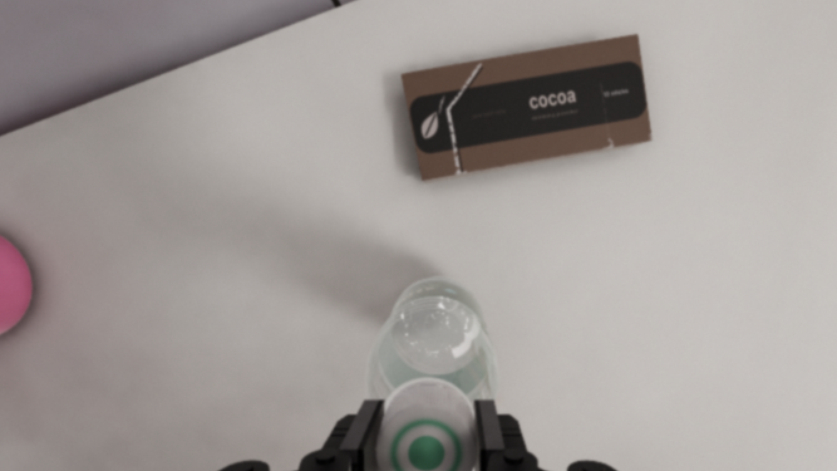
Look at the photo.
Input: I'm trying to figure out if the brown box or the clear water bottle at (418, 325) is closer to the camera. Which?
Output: The clear water bottle
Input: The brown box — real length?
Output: Approx. 149 millimetres
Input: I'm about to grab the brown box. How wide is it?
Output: Approx. 68 millimetres
